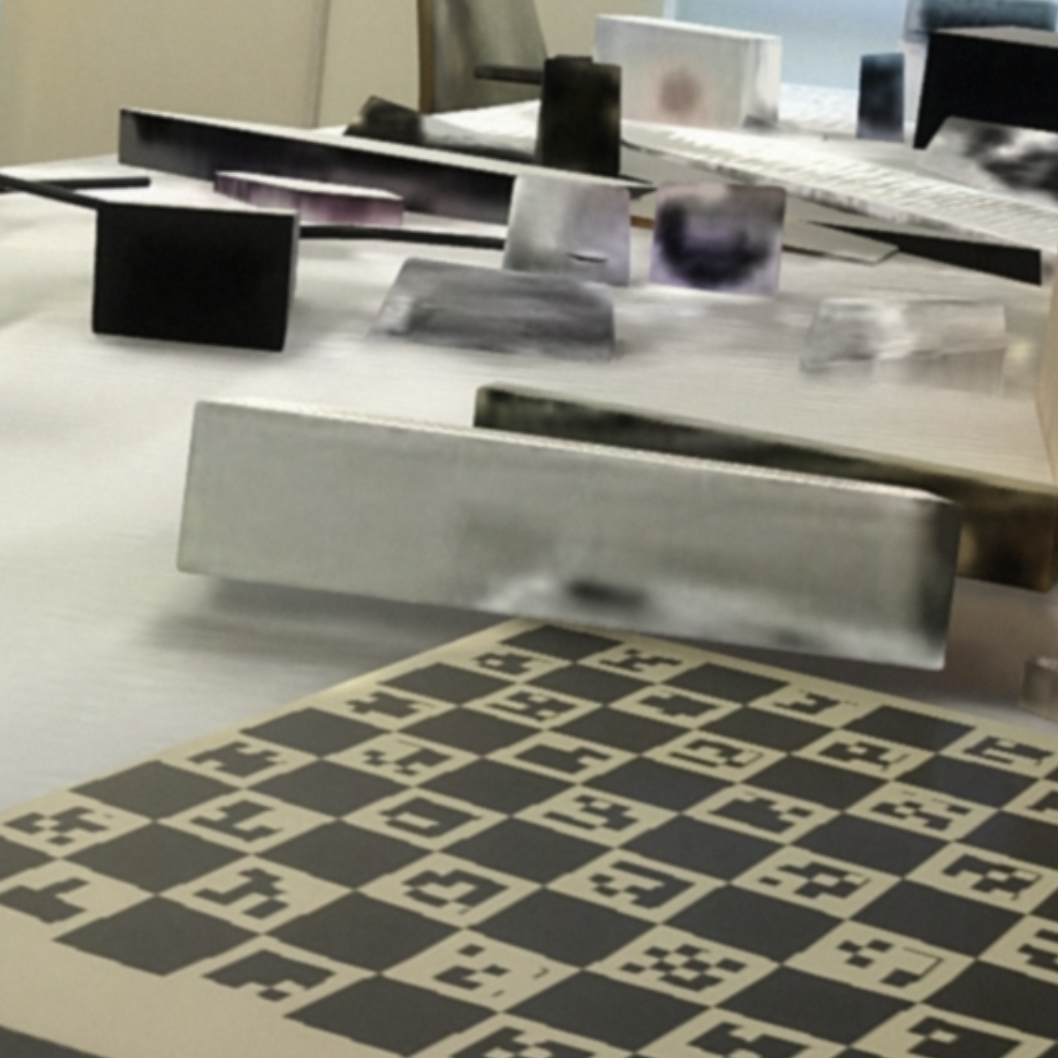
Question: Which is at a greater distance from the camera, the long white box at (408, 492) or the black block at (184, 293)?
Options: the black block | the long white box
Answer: the black block

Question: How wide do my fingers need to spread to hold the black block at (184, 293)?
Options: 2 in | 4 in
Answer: 2 in

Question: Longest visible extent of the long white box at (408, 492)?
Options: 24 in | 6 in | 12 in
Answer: 6 in

